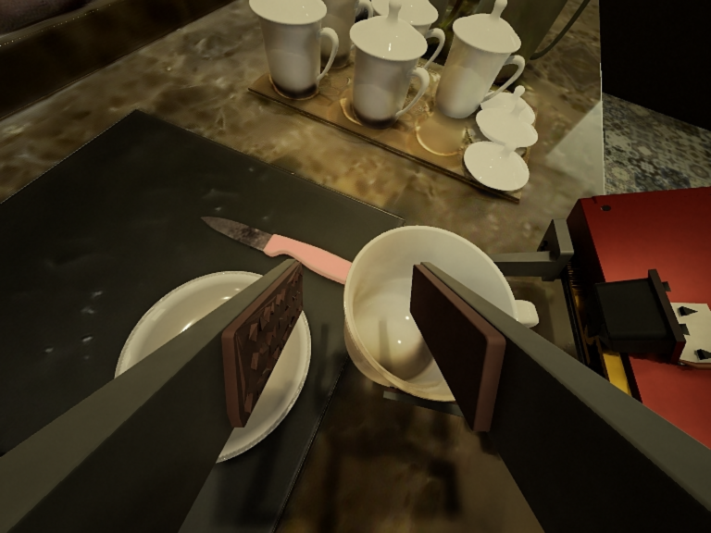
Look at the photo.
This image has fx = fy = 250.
Query: gripper to the white tea mug at (383,95) move?? left right up down fwd back
I need it in inches. Use a full sentence.
Result: Getting the fingertips onto the white tea mug at (383,95) requires moving 1.5 in to the right, 6.8 in up and 11.2 in forward.
Query: vertical offset, wrist-cam image, gripper line to the spot at (592,349)
I need it in inches. Use a full sentence.
Result: Measured in the wrist cam image, the spot at (592,349)'s vertical distance from the end effector's aim line is 1.6 in down.
Query: Are you pointing at the knife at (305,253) closely enough that the miss is under 1 in?
Result: no
Query: Report the distance the knife lies ahead of the fingertips along the gripper's heading. I need it in inches. Use a full sentence.
Result: In the gripper's forward direction, the gap from the tips to the knife measures 6.7 in.
Query: how far to the spot at (10,392) from gripper tips in each direction
I need it in inches. Use a full sentence.
Result: The hand-frame displacement from the fingertips to the spot at (10,392) is 10.6 in to the left, 4.4 in down and 3.0 in forward.
Query: Whether the spot at (592,349) is to the gripper's right.
Result: yes
Query: Measured only along the gripper's pointing direction, how far away from the fingertips is the spot at (592,349)? I need it in inches. Use a full sentence.
Result: The axial distance from the jaws to the spot at (592,349) is 0.9 in.
